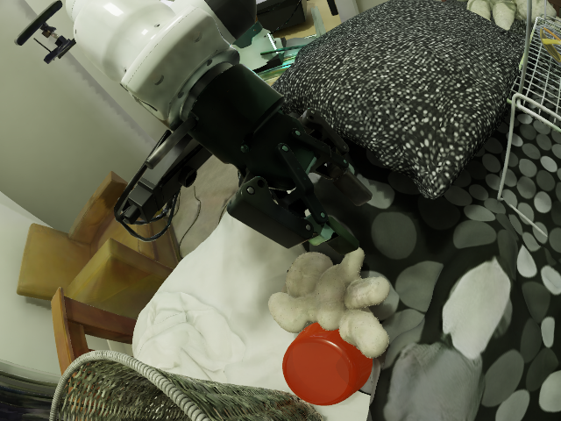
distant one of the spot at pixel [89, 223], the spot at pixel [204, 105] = the spot at pixel [89, 223]
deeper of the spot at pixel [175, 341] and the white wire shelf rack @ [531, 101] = the spot at pixel [175, 341]
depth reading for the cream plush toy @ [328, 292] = 28.8 centimetres
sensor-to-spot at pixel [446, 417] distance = 15.3 centimetres
